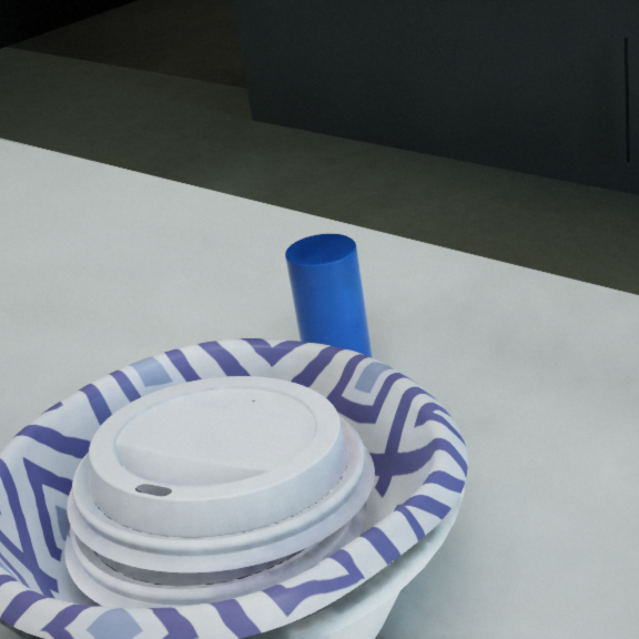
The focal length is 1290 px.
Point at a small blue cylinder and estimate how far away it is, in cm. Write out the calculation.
Pixel: (336, 303)
Edge pixels: (294, 303), (363, 292)
Span in pixels = √((363 − 294)² + (303 − 292)²) = 70 px
Actual span ≈ 2.9 cm
Depth = focal length × actual span / span in pixels = 1290 × 2.9 / 70 = 53.4 cm
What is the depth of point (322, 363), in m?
0.442
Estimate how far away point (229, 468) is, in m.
0.374
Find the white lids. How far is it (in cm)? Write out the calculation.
Pixel: (267, 489)
Edge pixels: (67, 504), (363, 445)
Span in pixels = √((363 − 67)² + (504 − 445)²) = 302 px
Actual span ≈ 9.0 cm
Depth = focal length × actual span / span in pixels = 1290 × 9.0 / 302 = 38.4 cm
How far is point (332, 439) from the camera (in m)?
0.381
